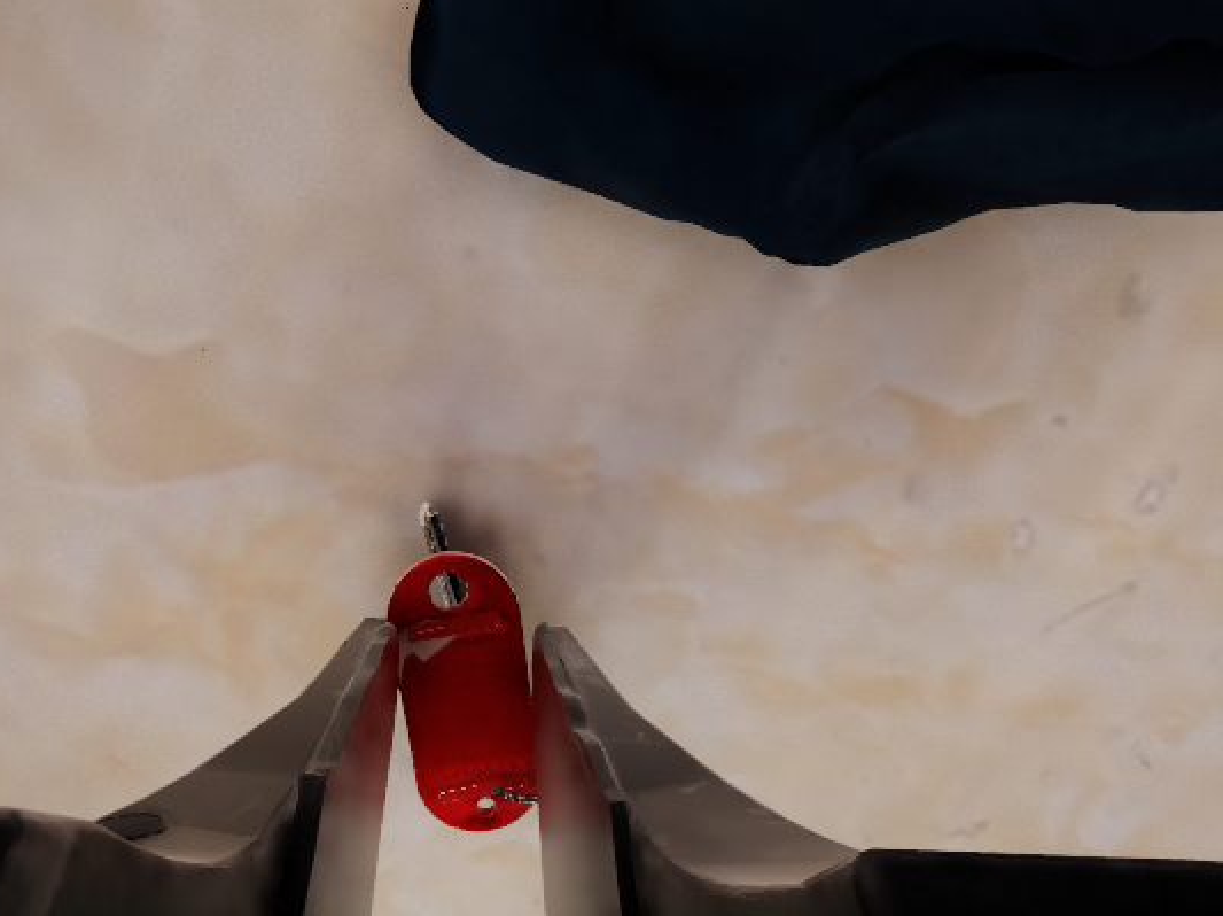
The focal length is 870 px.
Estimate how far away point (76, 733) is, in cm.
18.6
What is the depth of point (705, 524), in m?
0.170
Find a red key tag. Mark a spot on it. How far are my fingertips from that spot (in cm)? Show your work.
Where the fingertips would meet: at (464, 616), depth: about 13.9 cm
Red key tag: at (480, 648), depth: about 14.5 cm
Forward = object depth - fingertip depth = 14.5 - 13.9 = 0.6 cm
Right of the fingertips: about 0.2 cm
Down from the fingertips: about 0.6 cm
Total distance = sqrt(forward^2 + right^2 + down^2) = sqrt(0.6^2 + 0.2^2 + 0.6^2) = 0.9 cm
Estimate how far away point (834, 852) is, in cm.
6.4
